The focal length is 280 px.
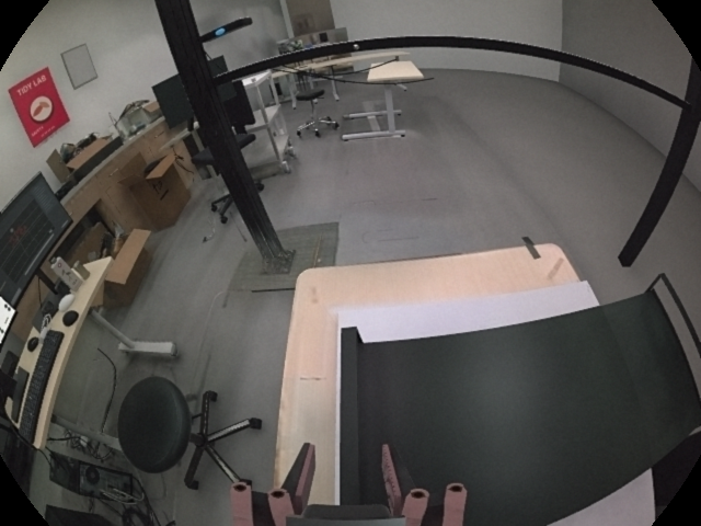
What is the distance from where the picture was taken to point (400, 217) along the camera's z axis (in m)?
1.623

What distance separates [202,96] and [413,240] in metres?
1.230

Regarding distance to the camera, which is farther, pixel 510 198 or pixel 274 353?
pixel 510 198

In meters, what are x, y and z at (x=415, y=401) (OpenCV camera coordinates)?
(0.058, 0.123, 0.218)

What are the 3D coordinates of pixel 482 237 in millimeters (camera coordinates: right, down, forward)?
(736, -143, 1411)

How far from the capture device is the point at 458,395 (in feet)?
0.703

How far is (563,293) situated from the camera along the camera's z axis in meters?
0.406

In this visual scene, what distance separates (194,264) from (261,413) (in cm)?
115.1

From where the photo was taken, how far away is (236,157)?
3.299 feet

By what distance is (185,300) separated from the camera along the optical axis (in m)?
1.448

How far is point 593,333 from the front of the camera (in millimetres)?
215

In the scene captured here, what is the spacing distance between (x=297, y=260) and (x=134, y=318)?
1219mm

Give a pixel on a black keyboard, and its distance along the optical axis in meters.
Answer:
(55,341), 0.537 meters

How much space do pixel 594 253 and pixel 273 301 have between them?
185.8 cm

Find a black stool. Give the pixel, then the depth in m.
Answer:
[154,402], 0.607 m

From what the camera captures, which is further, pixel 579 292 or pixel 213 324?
pixel 213 324

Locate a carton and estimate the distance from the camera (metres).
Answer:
[65,272], 0.663 metres

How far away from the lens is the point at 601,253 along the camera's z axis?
1.166 m

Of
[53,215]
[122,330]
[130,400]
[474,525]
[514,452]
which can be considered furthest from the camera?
[122,330]

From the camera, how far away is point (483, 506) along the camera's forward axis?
0.462ft
